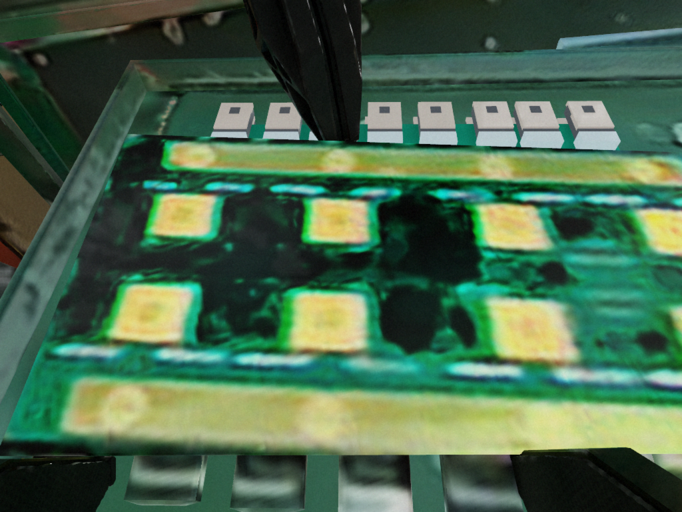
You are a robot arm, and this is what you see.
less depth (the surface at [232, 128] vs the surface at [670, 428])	The surface at [670, 428]
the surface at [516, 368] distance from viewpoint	0.096 m
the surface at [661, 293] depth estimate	0.106 m
